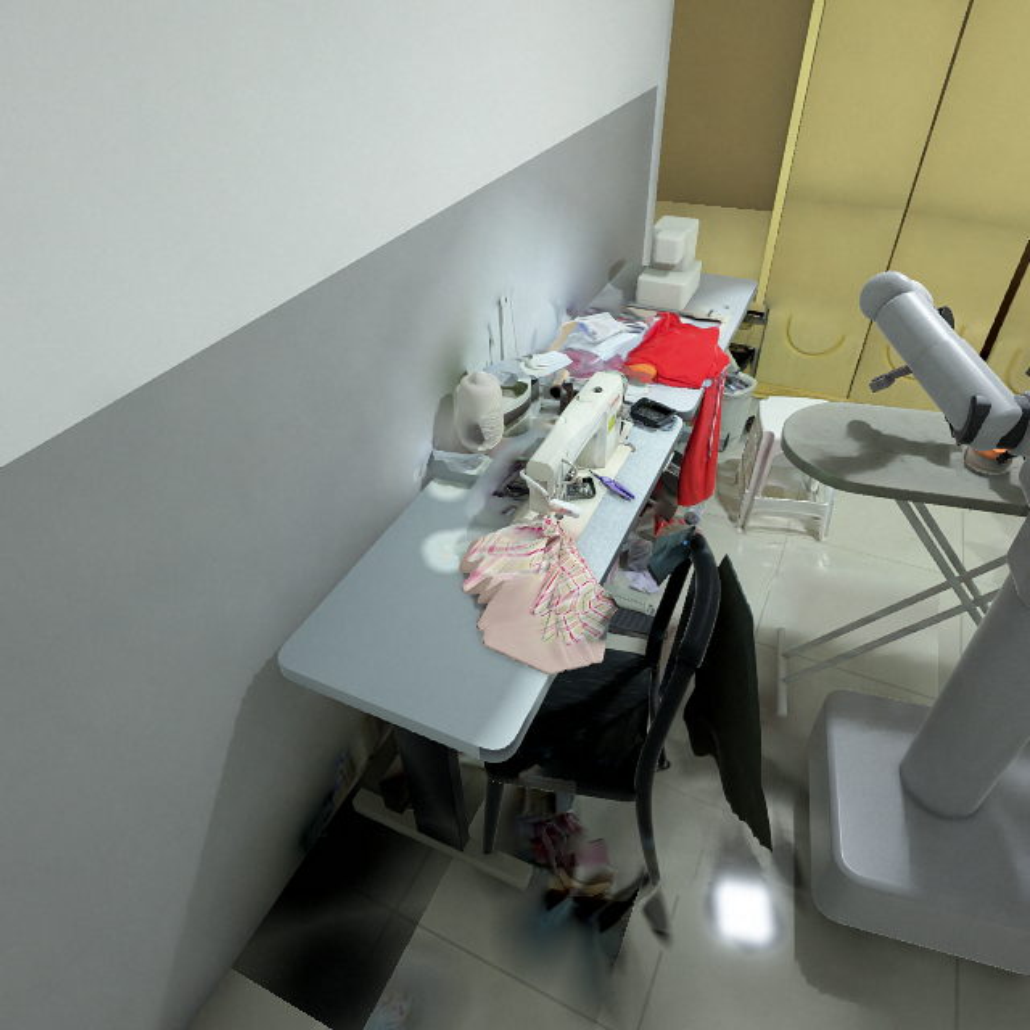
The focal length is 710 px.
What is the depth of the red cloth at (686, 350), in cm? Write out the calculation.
Real size ~ 28.4 cm
Edges: (640, 341), (728, 358)
Apparent size = sqrt((728 - 640)**2 + (358 - 341)**2) = 90 px
Distance = focal length * real size / apparent size = 710 * 28.4 / 90 = 224.0 cm
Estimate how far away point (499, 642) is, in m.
1.40
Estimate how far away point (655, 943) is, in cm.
162.8
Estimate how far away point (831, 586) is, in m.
2.49
